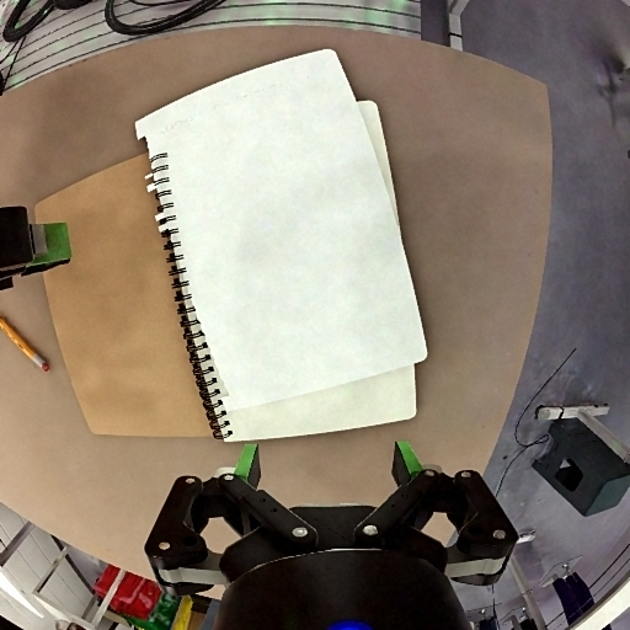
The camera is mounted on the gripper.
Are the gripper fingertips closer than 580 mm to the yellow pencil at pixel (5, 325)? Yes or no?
Yes.
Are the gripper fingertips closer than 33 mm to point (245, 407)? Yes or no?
No.
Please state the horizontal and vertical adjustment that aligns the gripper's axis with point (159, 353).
Left: 118 mm, then up: 60 mm.
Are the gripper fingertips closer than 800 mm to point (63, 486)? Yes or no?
Yes.
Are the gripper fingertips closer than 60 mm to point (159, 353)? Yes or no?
No.
